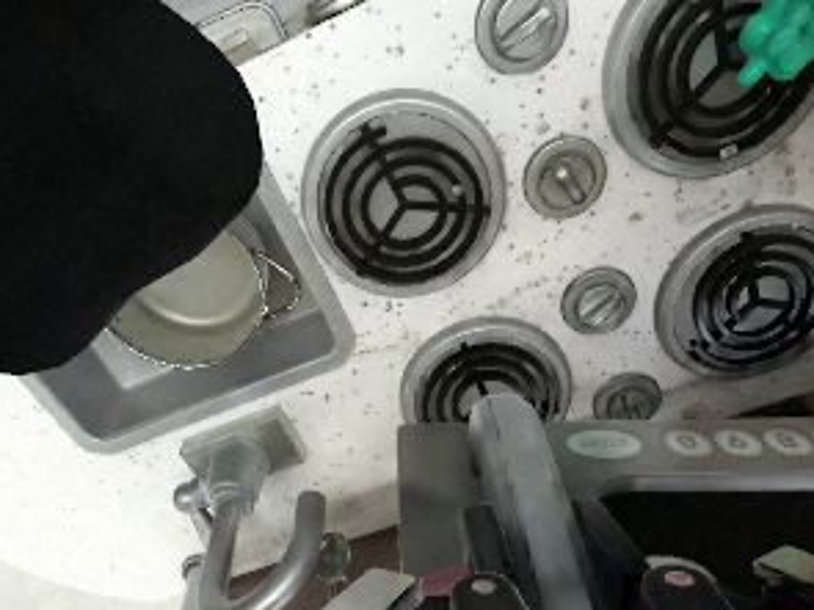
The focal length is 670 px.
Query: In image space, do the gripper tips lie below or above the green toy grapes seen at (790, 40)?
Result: below
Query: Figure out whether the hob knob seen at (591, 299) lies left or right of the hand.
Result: right
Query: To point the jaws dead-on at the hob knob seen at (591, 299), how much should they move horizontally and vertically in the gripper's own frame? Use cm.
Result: 11.0 centimetres to the right, 2.6 centimetres up
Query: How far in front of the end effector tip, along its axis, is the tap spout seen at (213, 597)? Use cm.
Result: 21.5 centimetres
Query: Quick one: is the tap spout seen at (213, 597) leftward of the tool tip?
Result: yep
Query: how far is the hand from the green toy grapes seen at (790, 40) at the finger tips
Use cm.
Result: 32.8 centimetres
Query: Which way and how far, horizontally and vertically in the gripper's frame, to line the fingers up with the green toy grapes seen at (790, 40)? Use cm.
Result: 17.2 centimetres to the right, 16.8 centimetres up
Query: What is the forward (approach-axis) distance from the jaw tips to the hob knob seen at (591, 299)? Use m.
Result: 0.321 metres
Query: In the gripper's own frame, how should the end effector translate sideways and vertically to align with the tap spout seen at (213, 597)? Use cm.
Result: 14.1 centimetres to the left, 14.5 centimetres down
